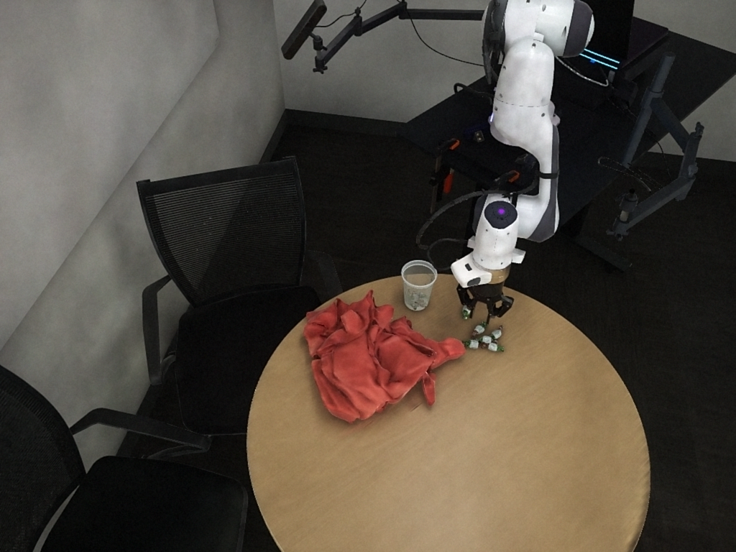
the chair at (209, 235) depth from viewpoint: 1.7 metres
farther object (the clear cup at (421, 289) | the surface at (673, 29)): the surface at (673, 29)
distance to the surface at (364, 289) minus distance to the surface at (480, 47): -1.2 metres
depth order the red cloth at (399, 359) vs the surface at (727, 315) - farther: the surface at (727, 315)
